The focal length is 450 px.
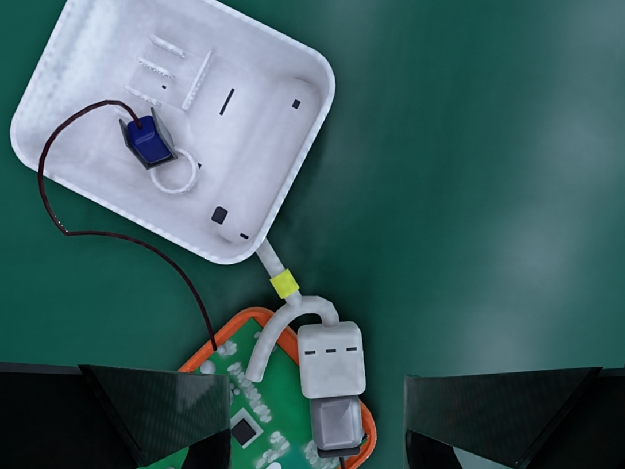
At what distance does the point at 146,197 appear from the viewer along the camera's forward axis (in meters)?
0.146

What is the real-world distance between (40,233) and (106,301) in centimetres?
3.3

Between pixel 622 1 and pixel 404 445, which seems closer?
pixel 404 445

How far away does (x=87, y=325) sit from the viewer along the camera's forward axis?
0.155 metres

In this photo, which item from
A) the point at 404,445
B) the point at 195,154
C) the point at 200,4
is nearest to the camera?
the point at 404,445

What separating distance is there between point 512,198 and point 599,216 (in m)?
0.028

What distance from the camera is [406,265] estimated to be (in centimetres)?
15.2

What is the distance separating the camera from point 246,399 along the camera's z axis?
14.6 cm

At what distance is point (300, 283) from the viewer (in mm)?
153

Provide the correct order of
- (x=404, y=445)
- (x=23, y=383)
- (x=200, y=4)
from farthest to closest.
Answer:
(x=200, y=4)
(x=404, y=445)
(x=23, y=383)

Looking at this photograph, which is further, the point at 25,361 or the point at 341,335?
the point at 25,361

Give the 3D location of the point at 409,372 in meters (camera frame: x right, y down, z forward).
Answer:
(0.033, 0.047, 0.154)

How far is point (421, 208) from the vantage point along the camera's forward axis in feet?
0.496

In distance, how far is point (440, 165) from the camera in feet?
0.493

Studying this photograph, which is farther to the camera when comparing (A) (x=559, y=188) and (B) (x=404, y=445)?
(A) (x=559, y=188)

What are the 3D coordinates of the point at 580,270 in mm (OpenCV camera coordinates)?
(88, 12, 152)

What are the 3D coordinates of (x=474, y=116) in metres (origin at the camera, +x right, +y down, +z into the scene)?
(0.053, -0.039, 0.149)

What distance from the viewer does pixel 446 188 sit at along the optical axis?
0.494 ft

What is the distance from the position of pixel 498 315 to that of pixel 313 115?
89 millimetres

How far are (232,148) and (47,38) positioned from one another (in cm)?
7.4

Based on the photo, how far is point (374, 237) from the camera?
152mm

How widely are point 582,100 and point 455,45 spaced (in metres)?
0.045

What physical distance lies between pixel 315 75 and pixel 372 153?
1.27 inches
